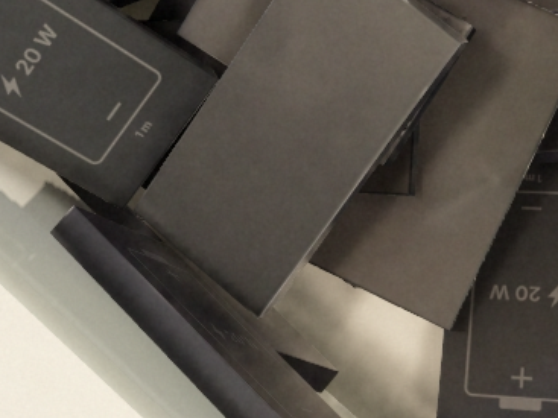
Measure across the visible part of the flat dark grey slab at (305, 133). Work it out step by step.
Real span ≈ 9.6 cm
Endpoints: (223, 73), (366, 179)
Span in the image = √((366 - 223)² + (179 - 73)²) = 178 px
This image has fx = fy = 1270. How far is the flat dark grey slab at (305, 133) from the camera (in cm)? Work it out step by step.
Depth = focal length × real span / span in the image = 1270 × 9.6 / 178 = 68.5 cm
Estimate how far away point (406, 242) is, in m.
0.729
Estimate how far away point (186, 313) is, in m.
0.607
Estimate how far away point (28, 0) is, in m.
0.662
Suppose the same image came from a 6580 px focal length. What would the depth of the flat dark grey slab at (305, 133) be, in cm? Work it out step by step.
Depth = focal length × real span / span in the image = 6580 × 9.6 / 178 = 354.9 cm
